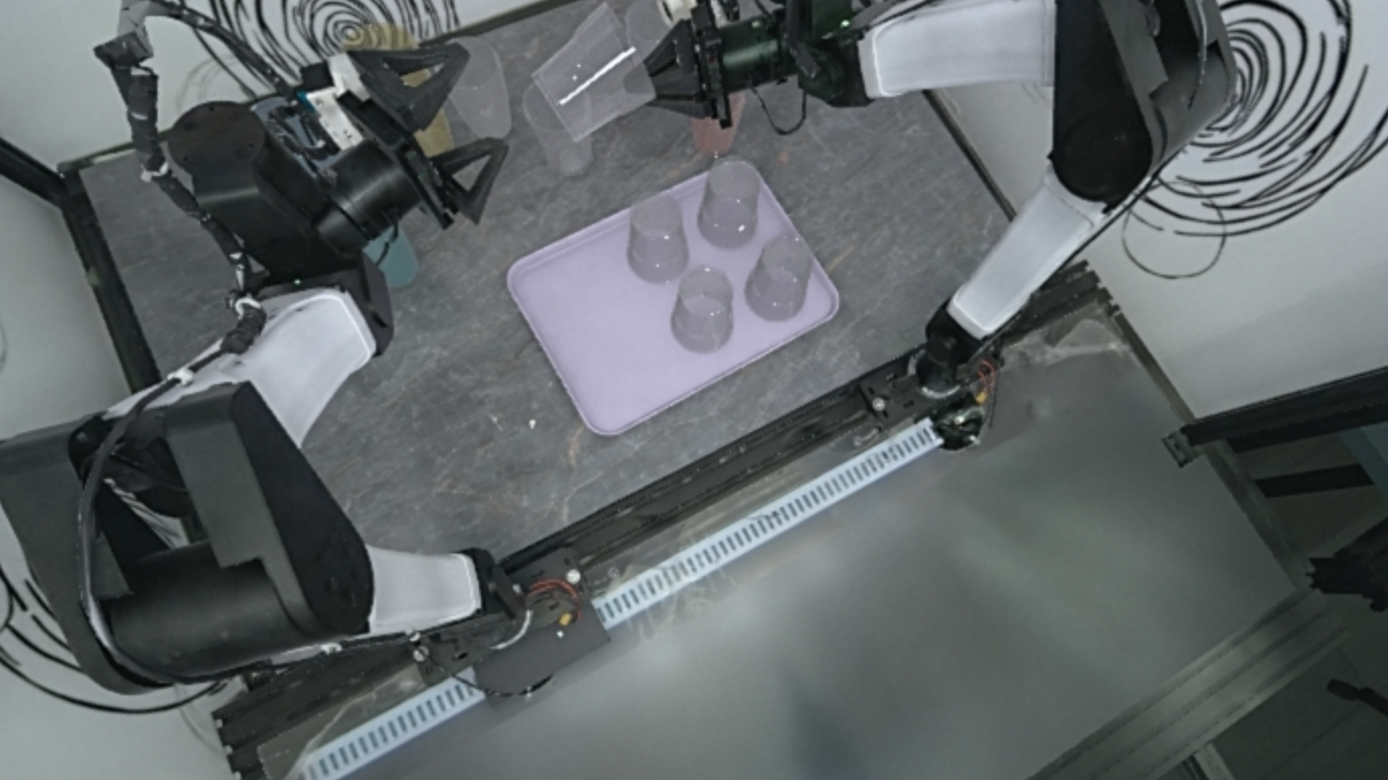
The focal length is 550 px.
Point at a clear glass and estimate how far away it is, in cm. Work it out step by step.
Location: (708, 302)
Opposite edges: (702, 264), (702, 353)
Span in the image = 353 - 264 = 89 px
Actual span: about 11.2 cm
Distance from the camera = focal length * actual span / span in the image = 550 * 11.2 / 89 = 69.2 cm
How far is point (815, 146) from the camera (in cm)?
81.1
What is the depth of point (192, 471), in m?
0.227
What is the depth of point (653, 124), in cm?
79.7
